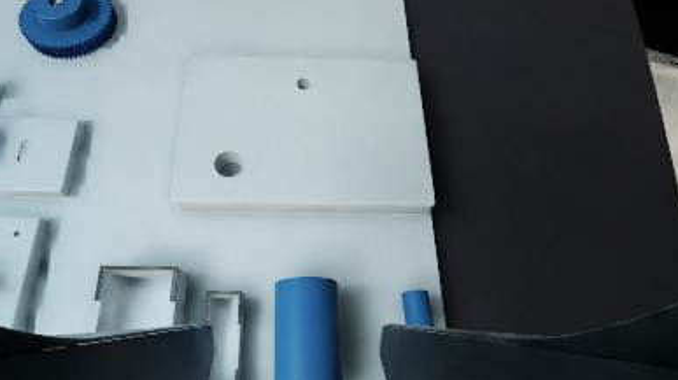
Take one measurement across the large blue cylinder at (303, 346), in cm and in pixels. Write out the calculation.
Physical size ≈ 3.1 cm
Edges: (275, 346), (341, 346)
Size in pixels = 341 - 275 = 66 px
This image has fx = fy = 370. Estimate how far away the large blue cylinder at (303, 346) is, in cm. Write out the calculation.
Distance from the camera = focal length · physical size / size in pixels = 370 · 3.1 / 66 = 17.4 cm
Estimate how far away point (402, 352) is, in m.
0.089
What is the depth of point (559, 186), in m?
0.242
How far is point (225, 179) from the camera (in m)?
0.214
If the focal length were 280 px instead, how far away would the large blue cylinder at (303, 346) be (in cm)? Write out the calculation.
Distance from the camera = focal length · physical size / size in pixels = 280 · 3.1 / 66 = 13.2 cm
